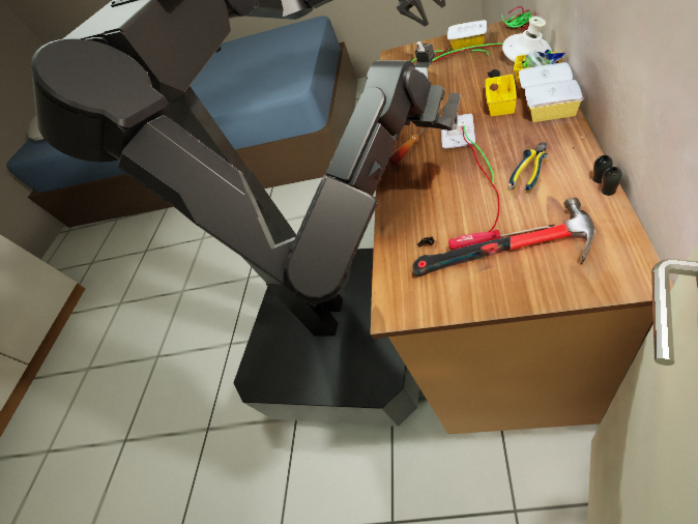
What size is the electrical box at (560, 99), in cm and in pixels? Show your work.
Physical span ≈ 12.1 cm
Edge pixels: (527, 104), (582, 96)
Span in pixels = sqrt((582 - 527)^2 + (104 - 96)^2) = 56 px
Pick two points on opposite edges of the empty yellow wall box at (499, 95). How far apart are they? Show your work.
Physical span ≈ 8.2 cm
Edge pixels: (486, 97), (516, 93)
Span in pixels = sqrt((516 - 486)^2 + (97 - 93)^2) = 30 px
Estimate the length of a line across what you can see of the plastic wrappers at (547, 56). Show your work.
Physical span ≈ 10.7 cm
Edge pixels: (525, 59), (564, 54)
Span in pixels = sqrt((564 - 525)^2 + (59 - 54)^2) = 39 px
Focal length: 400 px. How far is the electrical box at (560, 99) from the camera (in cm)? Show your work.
Depth = focal length * physical span / span in pixels = 400 * 12.1 / 56 = 86.4 cm
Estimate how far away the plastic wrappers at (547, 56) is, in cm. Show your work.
Depth = focal length * physical span / span in pixels = 400 * 10.7 / 39 = 109.7 cm
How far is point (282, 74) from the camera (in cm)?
219.0
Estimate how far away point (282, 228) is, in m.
1.109
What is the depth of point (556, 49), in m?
1.085
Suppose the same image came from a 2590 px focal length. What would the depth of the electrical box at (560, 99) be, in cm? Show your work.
Depth = focal length * physical span / span in pixels = 2590 * 12.1 / 56 = 559.6 cm
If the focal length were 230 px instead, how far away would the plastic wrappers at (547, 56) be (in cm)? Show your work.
Depth = focal length * physical span / span in pixels = 230 * 10.7 / 39 = 63.1 cm
